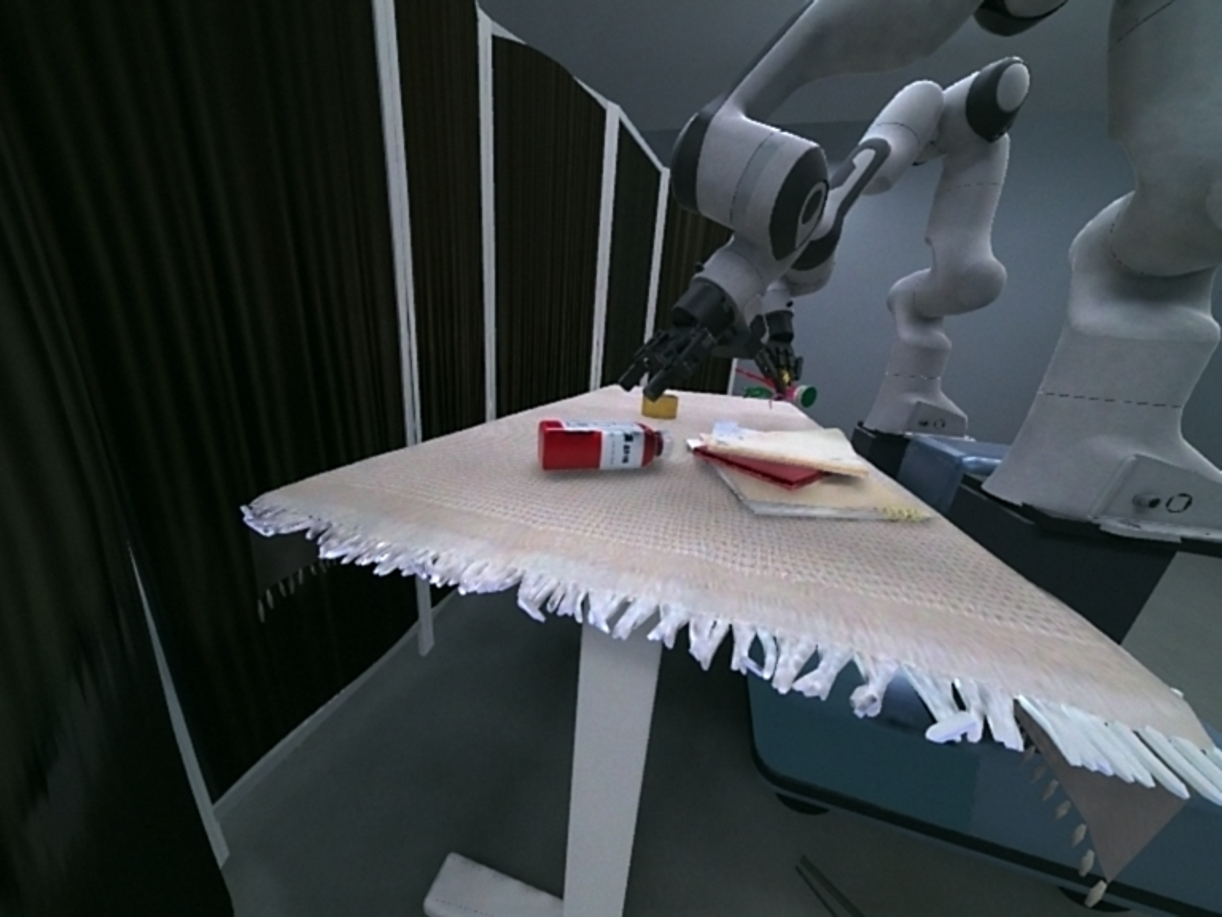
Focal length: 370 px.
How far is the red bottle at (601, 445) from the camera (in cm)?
51.4
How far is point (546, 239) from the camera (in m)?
1.276
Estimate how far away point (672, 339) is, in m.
0.475
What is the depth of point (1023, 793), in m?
0.560
